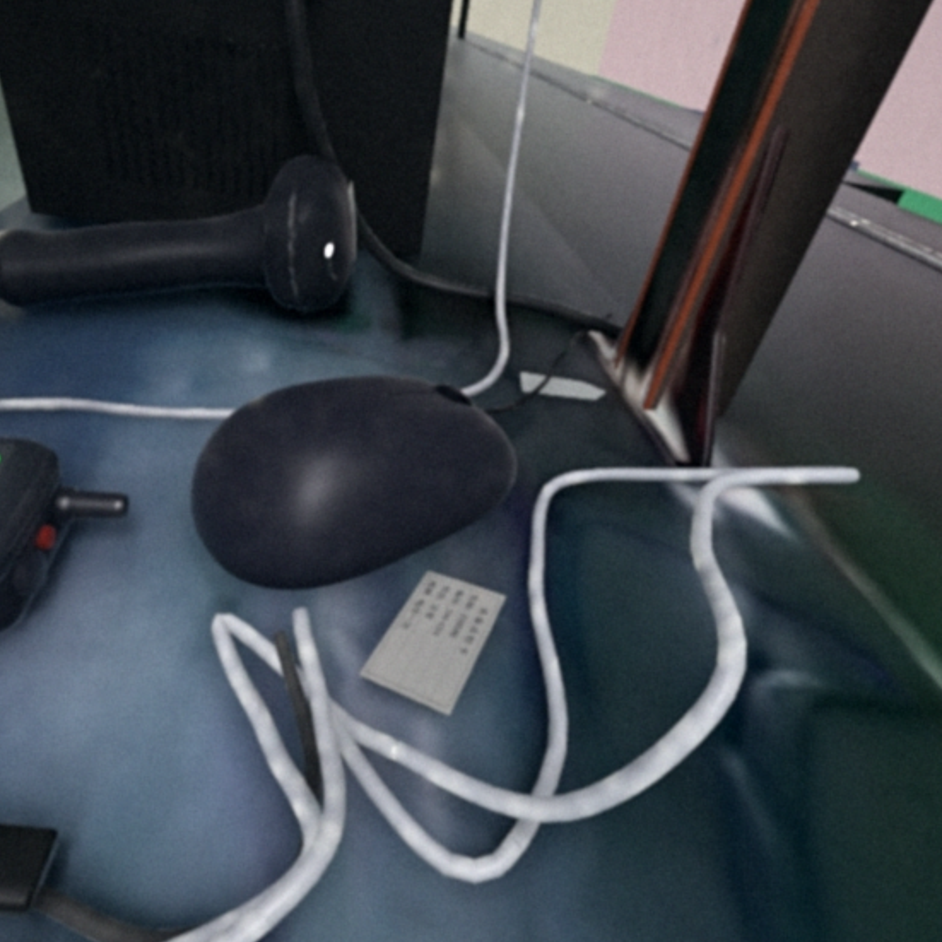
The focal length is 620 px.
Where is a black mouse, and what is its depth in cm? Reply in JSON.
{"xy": [387, 488], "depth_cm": 17.9}
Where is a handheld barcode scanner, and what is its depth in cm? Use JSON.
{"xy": [55, 265], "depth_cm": 27.2}
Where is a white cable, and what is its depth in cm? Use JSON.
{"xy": [481, 387], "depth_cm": 28.4}
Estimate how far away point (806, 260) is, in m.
0.580
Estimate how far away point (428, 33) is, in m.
0.340
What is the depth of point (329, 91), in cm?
35.2
